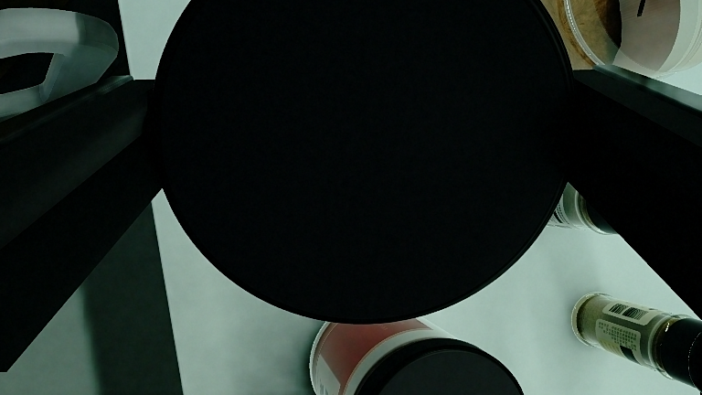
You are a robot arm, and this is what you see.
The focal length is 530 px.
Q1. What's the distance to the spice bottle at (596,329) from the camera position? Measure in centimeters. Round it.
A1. 36 cm.

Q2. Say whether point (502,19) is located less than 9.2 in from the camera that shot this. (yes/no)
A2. Yes.

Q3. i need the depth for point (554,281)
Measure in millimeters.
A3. 389 mm.

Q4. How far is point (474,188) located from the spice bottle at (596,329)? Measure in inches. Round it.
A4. 12 in.

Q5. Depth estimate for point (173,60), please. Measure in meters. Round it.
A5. 0.10 m.

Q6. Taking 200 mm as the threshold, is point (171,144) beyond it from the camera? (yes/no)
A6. No.

